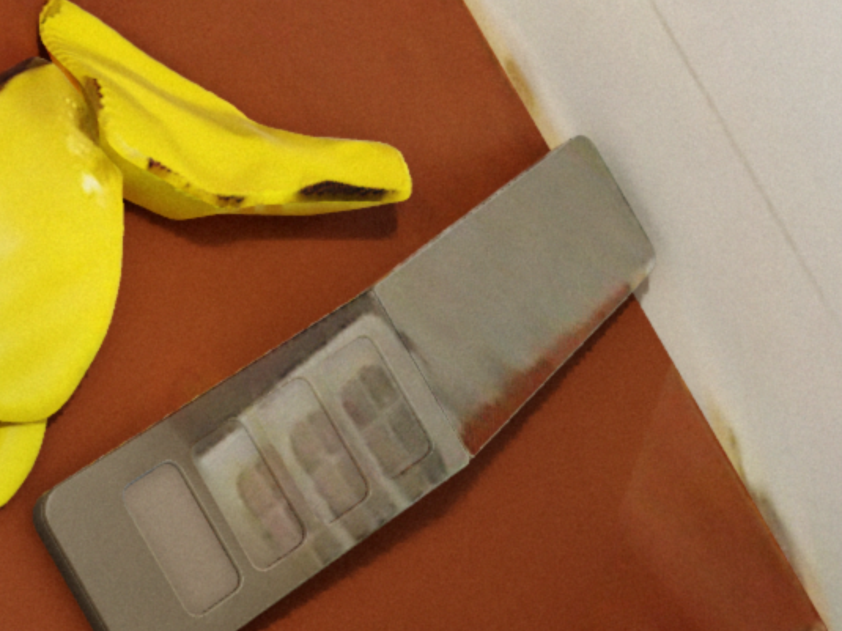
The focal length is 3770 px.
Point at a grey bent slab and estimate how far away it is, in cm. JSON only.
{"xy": [221, 463], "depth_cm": 179.0}
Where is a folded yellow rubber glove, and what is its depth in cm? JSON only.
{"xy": [158, 139], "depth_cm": 180.2}
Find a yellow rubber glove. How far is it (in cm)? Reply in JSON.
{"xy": [21, 257], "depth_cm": 176.4}
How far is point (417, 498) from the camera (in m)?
1.81
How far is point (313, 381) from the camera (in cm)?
181.1
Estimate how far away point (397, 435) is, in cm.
182.1
